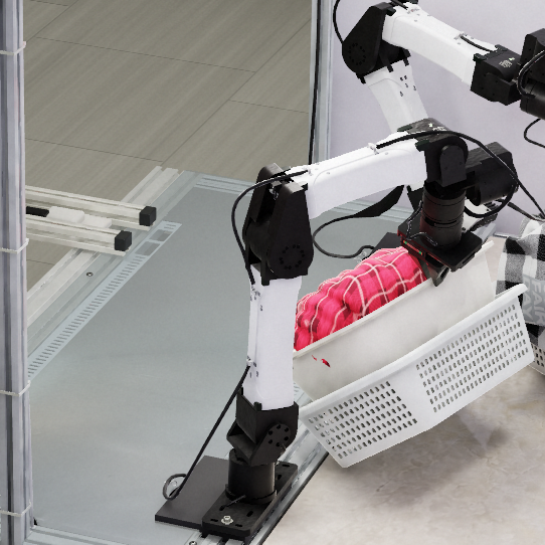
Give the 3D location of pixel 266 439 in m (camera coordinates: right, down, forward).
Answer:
(-0.007, 0.224, 4.205)

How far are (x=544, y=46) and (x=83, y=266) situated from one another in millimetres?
843

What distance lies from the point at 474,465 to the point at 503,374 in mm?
135

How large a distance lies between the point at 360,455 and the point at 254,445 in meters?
0.180

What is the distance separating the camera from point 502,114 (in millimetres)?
5061

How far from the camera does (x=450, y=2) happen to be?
5.013 m

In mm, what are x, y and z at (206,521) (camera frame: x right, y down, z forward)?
(-88, 332, 4207)

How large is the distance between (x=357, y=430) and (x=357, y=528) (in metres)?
0.154

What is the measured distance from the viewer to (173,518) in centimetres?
423.2

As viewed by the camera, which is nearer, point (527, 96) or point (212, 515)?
point (212, 515)

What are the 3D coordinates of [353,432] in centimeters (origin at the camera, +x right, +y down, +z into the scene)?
(11.1, 22.1, 433.6)

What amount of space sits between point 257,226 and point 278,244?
60mm

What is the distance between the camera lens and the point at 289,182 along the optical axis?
4.097m

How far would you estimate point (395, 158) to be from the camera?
4.125m

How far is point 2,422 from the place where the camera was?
4.116 m

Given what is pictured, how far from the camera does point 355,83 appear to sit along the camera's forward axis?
16.836 feet

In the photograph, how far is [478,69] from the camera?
15.512 ft

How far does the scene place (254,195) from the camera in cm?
413.5

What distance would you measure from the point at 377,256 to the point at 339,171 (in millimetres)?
333
